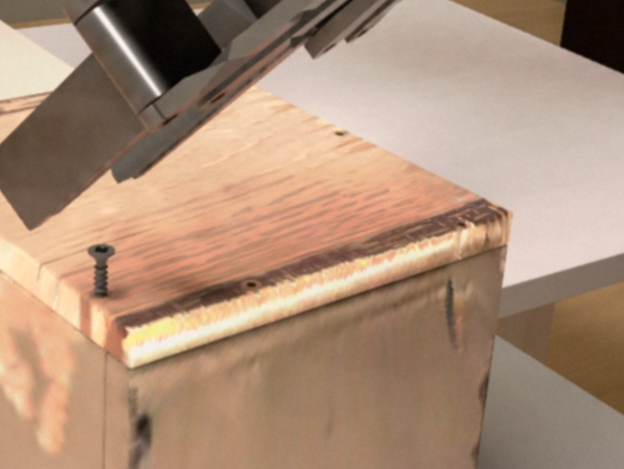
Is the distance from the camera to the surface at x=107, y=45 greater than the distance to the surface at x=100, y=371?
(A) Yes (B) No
B
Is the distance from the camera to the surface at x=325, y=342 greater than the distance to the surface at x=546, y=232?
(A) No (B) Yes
A
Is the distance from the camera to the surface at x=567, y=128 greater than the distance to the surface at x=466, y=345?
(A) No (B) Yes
B
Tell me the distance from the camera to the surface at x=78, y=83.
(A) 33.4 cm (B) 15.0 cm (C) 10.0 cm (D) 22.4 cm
A
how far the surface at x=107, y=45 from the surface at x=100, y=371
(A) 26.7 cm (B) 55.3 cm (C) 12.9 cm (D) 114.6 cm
C
